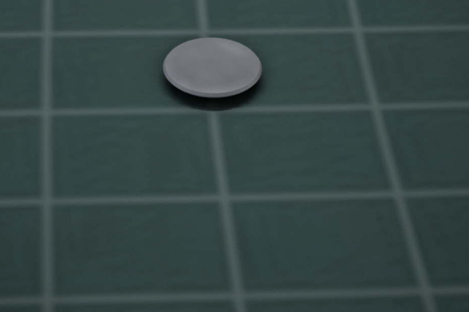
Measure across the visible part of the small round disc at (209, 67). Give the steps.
Physical span ~ 2.9 cm
Opposite edges: (163, 67), (261, 67)
Span in pixels = 261 - 163 = 98 px
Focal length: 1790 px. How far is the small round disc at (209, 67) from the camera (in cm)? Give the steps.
Depth = focal length * physical span / span in pixels = 1790 * 2.9 / 98 = 53.0 cm
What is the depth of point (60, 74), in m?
0.522
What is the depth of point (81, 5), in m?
0.552
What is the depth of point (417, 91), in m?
0.520
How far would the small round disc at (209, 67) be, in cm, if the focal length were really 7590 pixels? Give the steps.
Depth = focal length * physical span / span in pixels = 7590 * 2.9 / 98 = 224.6 cm
